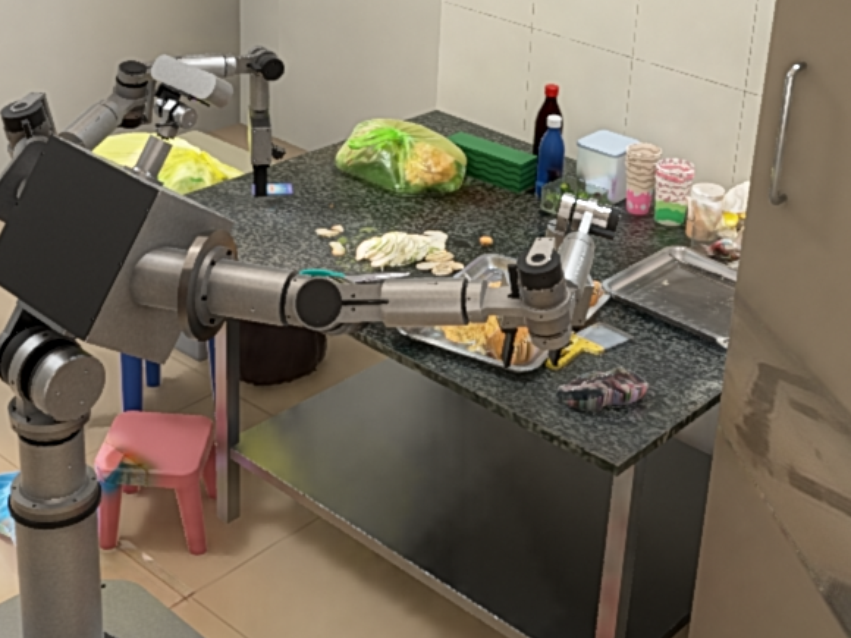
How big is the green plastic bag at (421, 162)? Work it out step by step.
Physical span ≈ 28.0 cm
Endpoints: (349, 138), (463, 176)
Apparent span = √((463 − 349)² + (176 − 138)²) = 120 px
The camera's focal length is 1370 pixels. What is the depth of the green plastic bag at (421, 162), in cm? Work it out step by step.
Distance = focal length × physical span ÷ apparent span = 1370 × 28.0 ÷ 120 = 319.7 cm
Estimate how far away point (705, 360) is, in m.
2.50
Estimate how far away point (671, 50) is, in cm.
310.2
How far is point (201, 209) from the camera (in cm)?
207.1
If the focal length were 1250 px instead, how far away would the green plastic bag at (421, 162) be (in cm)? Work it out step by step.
Distance = focal length × physical span ÷ apparent span = 1250 × 28.0 ÷ 120 = 291.7 cm
